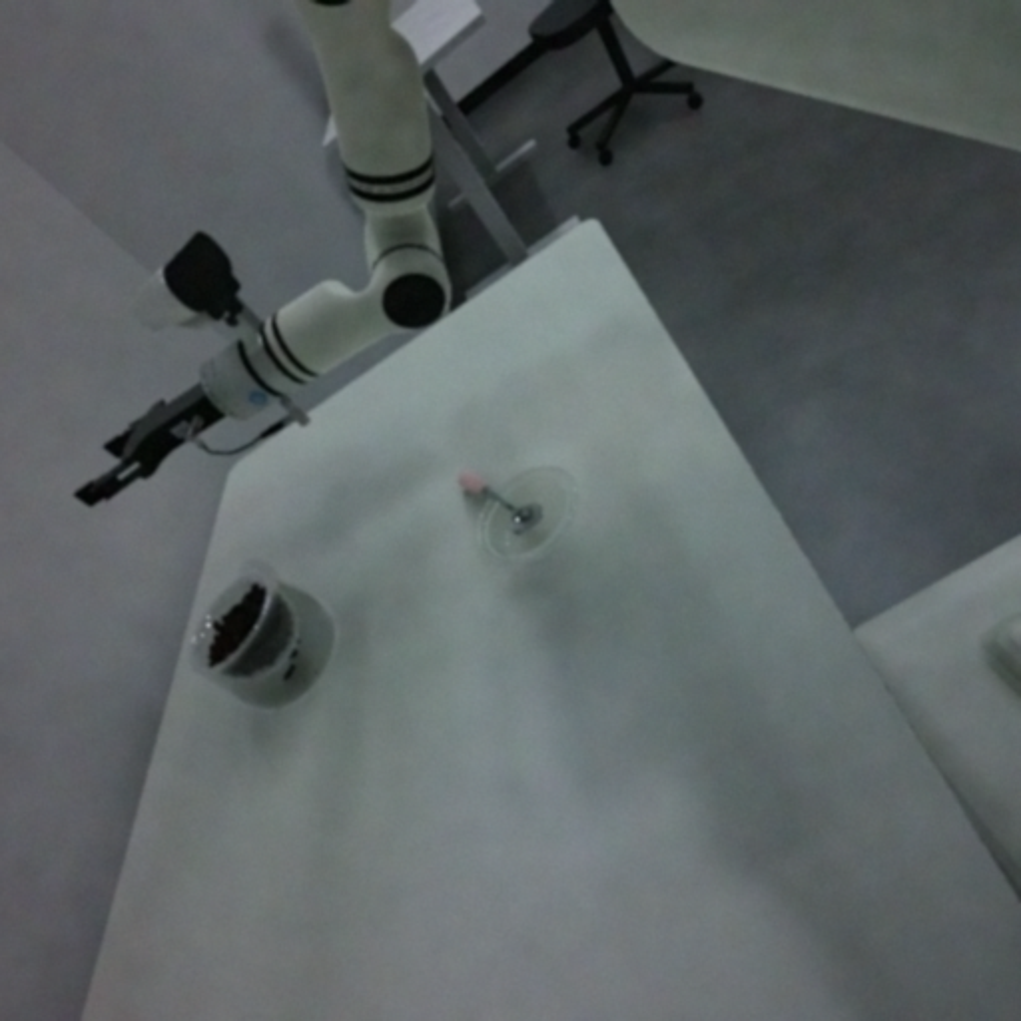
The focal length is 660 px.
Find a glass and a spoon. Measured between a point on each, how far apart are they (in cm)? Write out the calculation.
Glass: at (292, 637), depth ≈ 52.2 cm
Spoon: at (521, 517), depth ≈ 49.0 cm
Gap across the image ≈ 20.4 cm
Depth gap = 52.2 − 49.0 = 3.2 cm
Distance = √(gap across the image² + depth gap²) = √(20.4² + 3.2²) = 20.6 cm
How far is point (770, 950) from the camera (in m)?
0.283
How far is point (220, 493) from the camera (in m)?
0.931
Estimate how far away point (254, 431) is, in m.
1.075
